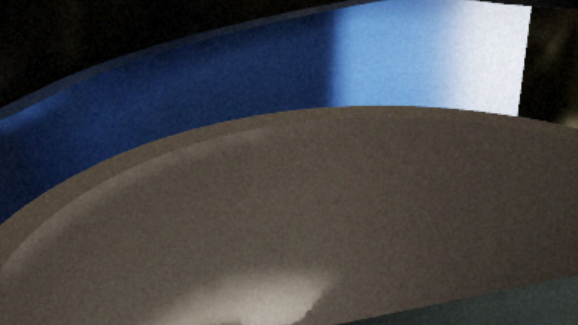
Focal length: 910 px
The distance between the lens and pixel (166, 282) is 10.9 centimetres.
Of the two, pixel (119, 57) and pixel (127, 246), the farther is pixel (119, 57).
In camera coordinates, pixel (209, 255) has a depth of 11.2 centimetres.
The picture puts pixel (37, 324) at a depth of 9.0 centimetres.
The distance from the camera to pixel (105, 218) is 9.8 centimetres.
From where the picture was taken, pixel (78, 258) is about 9.5 centimetres away.
